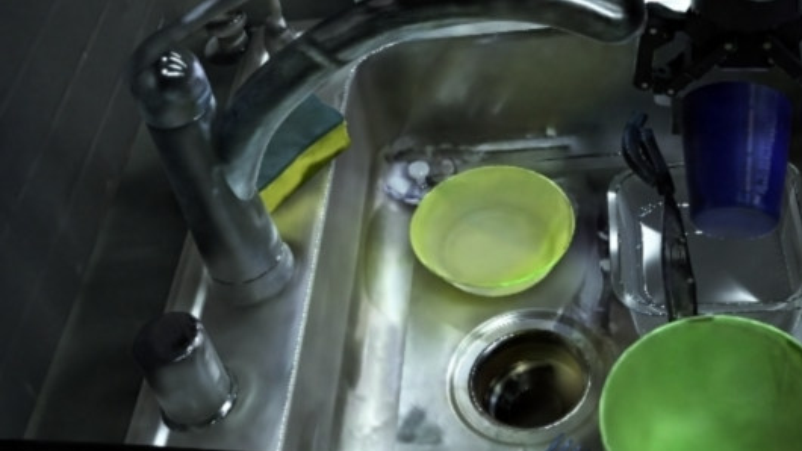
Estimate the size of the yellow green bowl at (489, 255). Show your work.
Physical size ≈ 12.0 cm
Opposite edges: (426, 194), (558, 260)
Apparent size = √((558 - 426)² + (260 - 194)²) = 148 px
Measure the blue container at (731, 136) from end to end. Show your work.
Physical size ≈ 11.3 cm
Opposite edges: (736, 81), (736, 238)
Apparent size = 238 - 81 = 157 px
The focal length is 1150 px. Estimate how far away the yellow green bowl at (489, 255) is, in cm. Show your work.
Depth = focal length · physical size / apparent size = 1150 · 12.0 / 148 = 93.2 cm
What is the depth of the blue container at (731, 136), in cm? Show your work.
Depth = focal length · physical size / apparent size = 1150 · 11.3 / 157 = 82.8 cm
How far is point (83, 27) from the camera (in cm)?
82.3
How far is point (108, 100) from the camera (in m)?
0.851
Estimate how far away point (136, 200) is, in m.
0.837
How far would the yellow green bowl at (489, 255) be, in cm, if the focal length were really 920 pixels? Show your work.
Depth = focal length · physical size / apparent size = 920 · 12.0 / 148 = 74.6 cm
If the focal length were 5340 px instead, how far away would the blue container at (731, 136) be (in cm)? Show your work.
Depth = focal length · physical size / apparent size = 5340 · 11.3 / 157 = 384.3 cm
